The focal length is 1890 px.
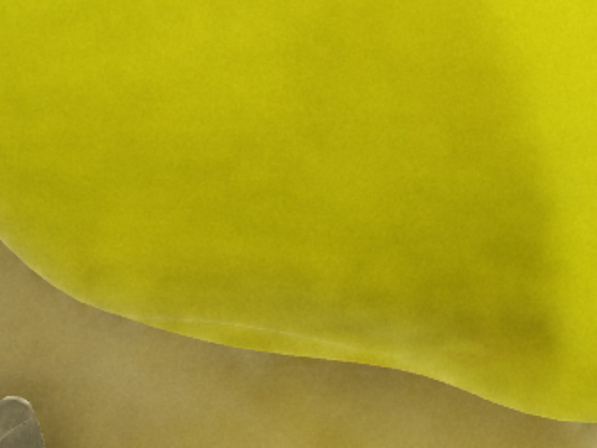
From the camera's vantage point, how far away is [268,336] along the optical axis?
138 mm

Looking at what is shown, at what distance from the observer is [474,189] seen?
0.11 m

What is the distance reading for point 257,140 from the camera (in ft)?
0.35

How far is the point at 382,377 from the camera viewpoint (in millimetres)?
176

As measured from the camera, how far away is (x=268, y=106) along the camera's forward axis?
0.352ft

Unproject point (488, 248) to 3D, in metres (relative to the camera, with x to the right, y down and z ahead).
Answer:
(0.011, 0.001, 0.109)

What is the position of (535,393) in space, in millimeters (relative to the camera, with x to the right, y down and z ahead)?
(16, 11, 125)

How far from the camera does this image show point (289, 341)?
13.8cm

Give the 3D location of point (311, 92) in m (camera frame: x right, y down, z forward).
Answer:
(0.001, -0.007, 0.107)

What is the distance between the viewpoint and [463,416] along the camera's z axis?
177 mm

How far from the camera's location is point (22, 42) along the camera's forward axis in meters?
0.11

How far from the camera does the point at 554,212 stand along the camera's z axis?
0.11 metres
